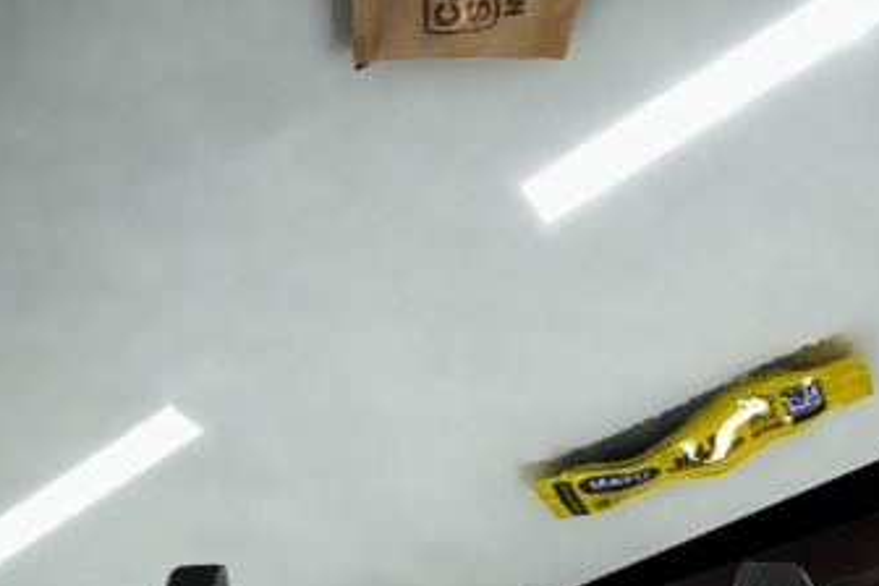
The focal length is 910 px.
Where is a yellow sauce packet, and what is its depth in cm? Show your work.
Pixel: (723, 440)
Endpoints: (554, 514), (863, 361)
Size in pixels = √((863 − 554)² + (514 − 361)²) = 345 px
Physical size ≈ 10.7 cm
Depth = focal length × physical size ÷ size in pixels = 910 × 10.7 ÷ 345 = 28.2 cm
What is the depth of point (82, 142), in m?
0.217
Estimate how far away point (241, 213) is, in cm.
23.2
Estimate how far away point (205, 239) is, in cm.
23.7
